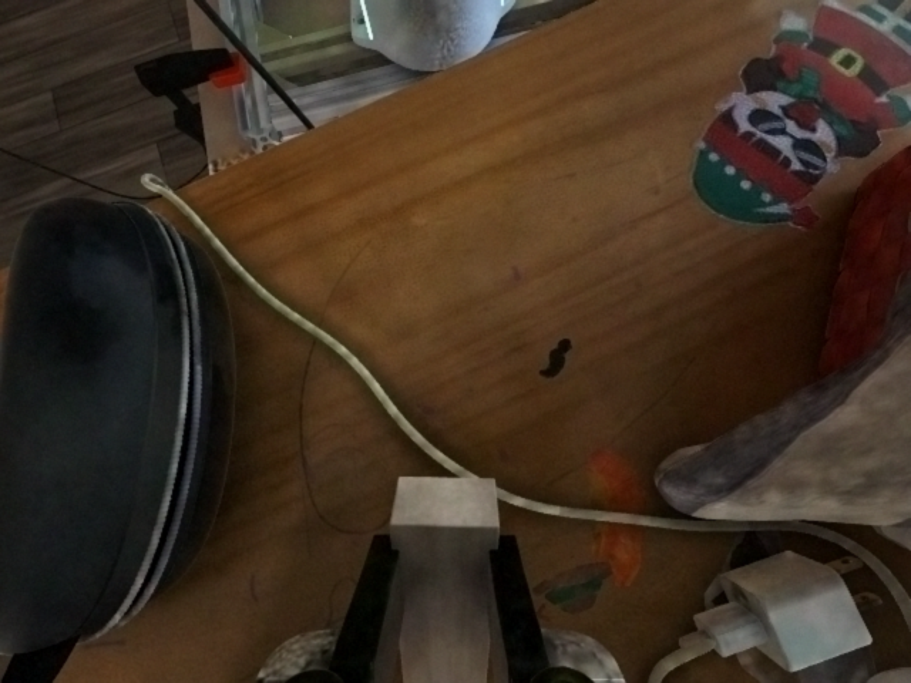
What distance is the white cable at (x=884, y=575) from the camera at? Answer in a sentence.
That's 0.139 metres.
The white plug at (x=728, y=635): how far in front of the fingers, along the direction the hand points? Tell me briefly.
0.033 metres forward.
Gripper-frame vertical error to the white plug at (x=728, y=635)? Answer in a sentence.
Shift 0.048 metres down.
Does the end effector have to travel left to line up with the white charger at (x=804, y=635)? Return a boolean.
False
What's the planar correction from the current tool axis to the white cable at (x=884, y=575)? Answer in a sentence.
Shift 0.150 metres right and 0.028 metres down.
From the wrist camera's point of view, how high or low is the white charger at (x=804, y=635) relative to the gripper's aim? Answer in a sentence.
Shift 0.044 metres down to line up.
